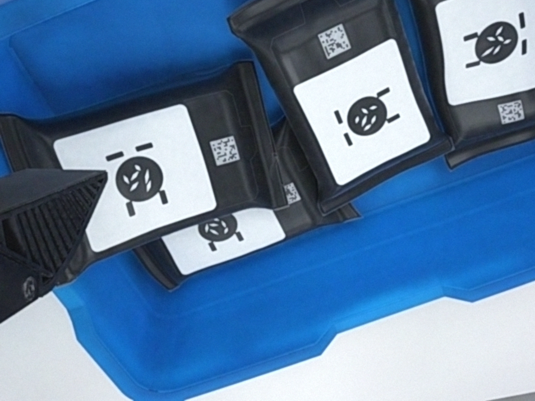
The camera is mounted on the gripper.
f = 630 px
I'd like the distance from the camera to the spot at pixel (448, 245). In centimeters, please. 37.4cm or so.
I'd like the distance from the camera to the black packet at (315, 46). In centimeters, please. 29.7cm or so.
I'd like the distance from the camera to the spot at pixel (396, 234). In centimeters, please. 38.9cm or so.
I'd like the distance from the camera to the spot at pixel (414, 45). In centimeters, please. 34.8cm or so.
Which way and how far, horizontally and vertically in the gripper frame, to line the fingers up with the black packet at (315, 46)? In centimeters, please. The gripper should go 6.5cm right and 1.1cm up.
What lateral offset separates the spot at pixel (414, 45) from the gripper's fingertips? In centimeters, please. It's 11.5cm right.
